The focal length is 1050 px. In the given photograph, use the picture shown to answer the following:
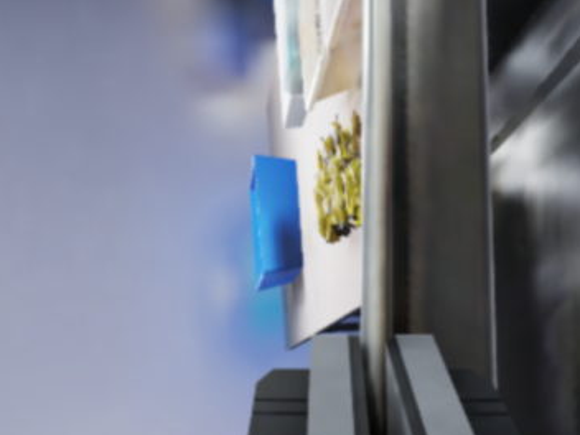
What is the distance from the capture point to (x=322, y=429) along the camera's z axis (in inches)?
4.46

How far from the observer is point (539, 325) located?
12.35 inches

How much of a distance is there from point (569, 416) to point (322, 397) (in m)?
0.180

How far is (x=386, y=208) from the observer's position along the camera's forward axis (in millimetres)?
143

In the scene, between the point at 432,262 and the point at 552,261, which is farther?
the point at 552,261

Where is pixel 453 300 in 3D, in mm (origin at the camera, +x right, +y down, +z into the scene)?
(25, 13, 161)

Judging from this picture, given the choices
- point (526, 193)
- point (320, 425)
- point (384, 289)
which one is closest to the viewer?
point (320, 425)

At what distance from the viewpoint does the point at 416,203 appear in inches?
6.34

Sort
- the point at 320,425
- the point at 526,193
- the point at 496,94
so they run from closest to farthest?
1. the point at 320,425
2. the point at 526,193
3. the point at 496,94

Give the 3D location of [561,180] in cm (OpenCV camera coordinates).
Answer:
(7.7, -1.0, 29.7)

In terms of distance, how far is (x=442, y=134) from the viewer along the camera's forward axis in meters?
0.165

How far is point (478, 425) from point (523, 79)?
241 mm

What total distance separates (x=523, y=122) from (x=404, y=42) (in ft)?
0.604

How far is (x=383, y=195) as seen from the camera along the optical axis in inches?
5.63

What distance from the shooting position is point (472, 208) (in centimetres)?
16.6

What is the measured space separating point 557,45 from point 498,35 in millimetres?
57

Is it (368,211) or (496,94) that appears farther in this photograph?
(496,94)

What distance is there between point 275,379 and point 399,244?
0.107 ft

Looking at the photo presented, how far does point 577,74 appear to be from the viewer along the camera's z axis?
0.285 metres

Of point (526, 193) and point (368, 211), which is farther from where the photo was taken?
point (526, 193)

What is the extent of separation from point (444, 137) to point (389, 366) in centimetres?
4.6

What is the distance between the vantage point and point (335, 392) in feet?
0.403

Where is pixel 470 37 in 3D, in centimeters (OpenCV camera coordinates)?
(2.9, -2.9, 17.1)
